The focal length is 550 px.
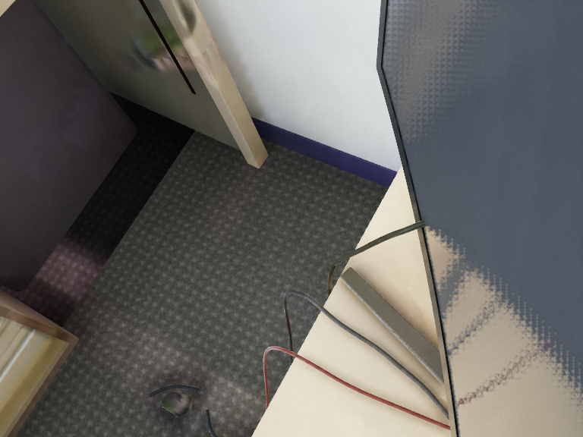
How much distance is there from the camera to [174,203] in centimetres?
160.9

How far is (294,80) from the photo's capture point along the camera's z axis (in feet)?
4.159

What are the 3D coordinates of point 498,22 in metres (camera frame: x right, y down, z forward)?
(0.087, -0.082, 0.233)

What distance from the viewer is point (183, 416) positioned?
4.398ft

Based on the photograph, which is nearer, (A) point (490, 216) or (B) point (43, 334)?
(A) point (490, 216)

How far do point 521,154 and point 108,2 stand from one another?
1.190 m

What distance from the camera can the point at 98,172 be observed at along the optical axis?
164.5 cm

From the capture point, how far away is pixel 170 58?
1.282 meters

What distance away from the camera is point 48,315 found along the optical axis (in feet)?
5.051

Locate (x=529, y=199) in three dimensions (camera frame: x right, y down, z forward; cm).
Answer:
(9.4, -0.7, 22.0)

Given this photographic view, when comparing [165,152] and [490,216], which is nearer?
[490,216]

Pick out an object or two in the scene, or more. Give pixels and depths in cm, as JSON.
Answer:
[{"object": "red cable", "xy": [395, 406], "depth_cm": 52.7}, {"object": "black cable", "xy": [390, 359], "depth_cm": 55.2}]

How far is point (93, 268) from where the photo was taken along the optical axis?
1.575 m

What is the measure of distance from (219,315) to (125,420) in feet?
1.112

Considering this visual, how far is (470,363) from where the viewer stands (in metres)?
0.339

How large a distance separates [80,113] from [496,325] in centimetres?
143.9

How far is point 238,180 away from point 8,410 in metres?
0.822
